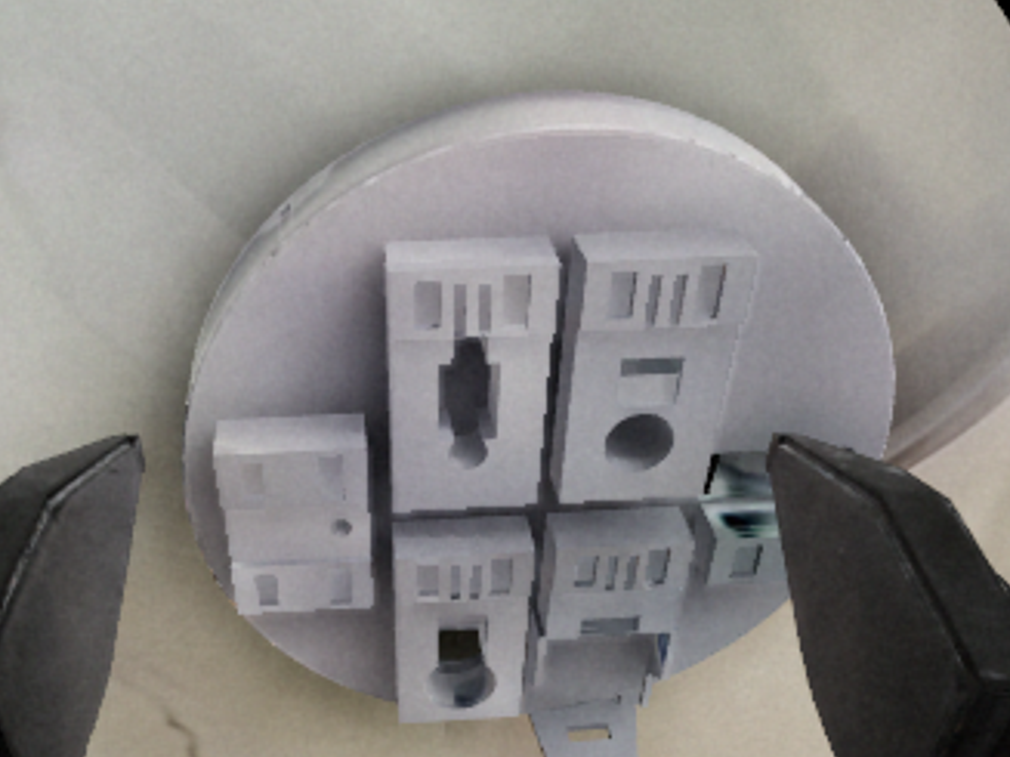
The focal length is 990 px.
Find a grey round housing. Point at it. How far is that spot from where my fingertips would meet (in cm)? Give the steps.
Where the fingertips would meet: pixel (453, 445), depth ≈ 13.3 cm
Grey round housing: pixel (418, 412), depth ≈ 13.0 cm
Forward = object depth - fingertip depth = 13.0 - 13.3 = -0.3 cm
Right of the fingertips ≈ -0.5 cm
Down from the fingertips ≈ -0.4 cm
Total distance = sqrt(forward^2 + right^2 + down^2) = sqrt((-0.3)^2 + (-0.5)^2 + (-0.4)^2) = 0.7 cm
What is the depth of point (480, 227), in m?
0.123
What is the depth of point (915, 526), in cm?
9.7
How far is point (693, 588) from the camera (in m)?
0.164
